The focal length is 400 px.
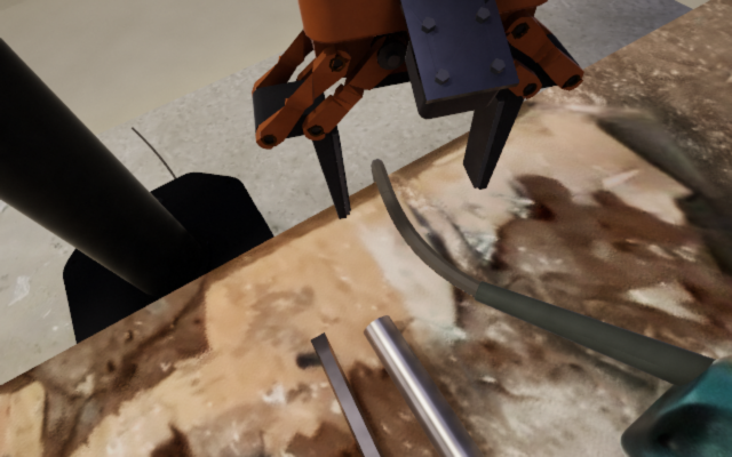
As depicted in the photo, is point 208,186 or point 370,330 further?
point 208,186

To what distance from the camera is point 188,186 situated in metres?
1.04

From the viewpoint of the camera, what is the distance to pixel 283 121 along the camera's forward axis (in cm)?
15.3

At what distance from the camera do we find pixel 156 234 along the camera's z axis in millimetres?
747

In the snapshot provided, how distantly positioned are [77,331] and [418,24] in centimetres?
102.2

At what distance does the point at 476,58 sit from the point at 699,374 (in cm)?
19.2

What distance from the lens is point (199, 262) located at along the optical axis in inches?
35.21

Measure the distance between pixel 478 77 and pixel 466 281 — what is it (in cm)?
14.9

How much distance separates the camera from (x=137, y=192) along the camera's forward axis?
2.287 ft

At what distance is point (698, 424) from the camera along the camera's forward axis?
0.17 meters

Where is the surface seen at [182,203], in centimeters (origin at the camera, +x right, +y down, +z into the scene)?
(-46.7, -6.3, 101.1)

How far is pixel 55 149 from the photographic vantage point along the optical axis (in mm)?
538

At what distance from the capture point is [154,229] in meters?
0.74

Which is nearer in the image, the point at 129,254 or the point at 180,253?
the point at 129,254

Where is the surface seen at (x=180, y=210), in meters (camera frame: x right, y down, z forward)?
(-0.468, -0.045, 1.001)

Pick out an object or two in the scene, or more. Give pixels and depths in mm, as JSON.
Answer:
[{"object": "teal impact driver", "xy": [679, 431], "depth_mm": 168}, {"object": "power cord", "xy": [448, 273], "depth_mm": 240}]

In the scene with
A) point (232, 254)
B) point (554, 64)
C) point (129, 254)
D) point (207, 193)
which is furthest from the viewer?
point (207, 193)

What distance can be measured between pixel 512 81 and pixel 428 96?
2.4 cm
